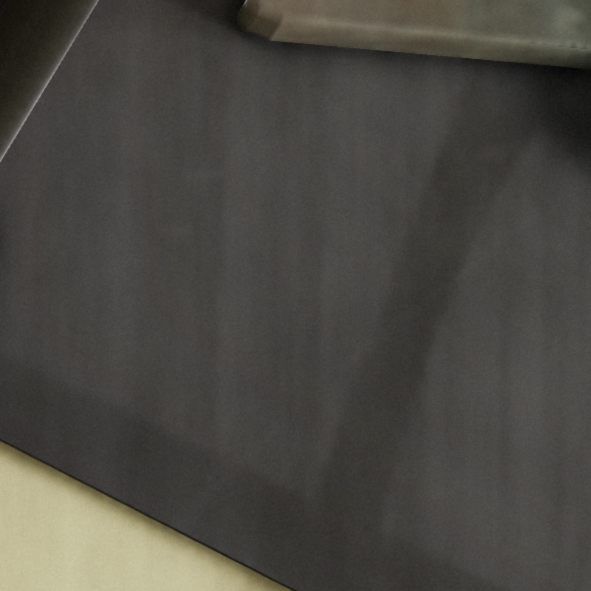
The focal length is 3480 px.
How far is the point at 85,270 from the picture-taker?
1.198 metres

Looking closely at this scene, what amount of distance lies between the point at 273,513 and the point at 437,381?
0.088 meters

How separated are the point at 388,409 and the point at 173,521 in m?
0.097

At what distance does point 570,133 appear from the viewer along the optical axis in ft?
4.287

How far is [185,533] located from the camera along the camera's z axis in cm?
116.5

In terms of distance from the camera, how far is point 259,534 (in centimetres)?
117.5

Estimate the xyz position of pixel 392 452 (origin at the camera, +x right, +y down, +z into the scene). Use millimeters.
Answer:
(34, 55, 1211)

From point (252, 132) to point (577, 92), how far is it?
0.458 ft

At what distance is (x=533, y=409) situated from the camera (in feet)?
4.073

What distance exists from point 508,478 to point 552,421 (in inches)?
1.25

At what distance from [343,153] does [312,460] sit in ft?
0.417

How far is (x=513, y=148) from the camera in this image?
50.91 inches

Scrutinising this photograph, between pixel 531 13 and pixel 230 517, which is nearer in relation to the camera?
pixel 230 517

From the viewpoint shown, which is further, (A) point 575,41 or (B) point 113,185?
(A) point 575,41

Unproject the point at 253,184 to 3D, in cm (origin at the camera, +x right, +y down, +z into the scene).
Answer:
(-1.5, -4.0, 124.1)

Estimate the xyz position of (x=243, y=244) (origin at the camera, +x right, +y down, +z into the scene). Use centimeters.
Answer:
(-1.8, -1.8, 122.8)

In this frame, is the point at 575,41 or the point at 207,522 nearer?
the point at 207,522

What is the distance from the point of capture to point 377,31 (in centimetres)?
127.5

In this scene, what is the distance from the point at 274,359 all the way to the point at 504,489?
9.3cm

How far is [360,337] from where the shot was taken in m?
1.228

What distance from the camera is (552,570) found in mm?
1213
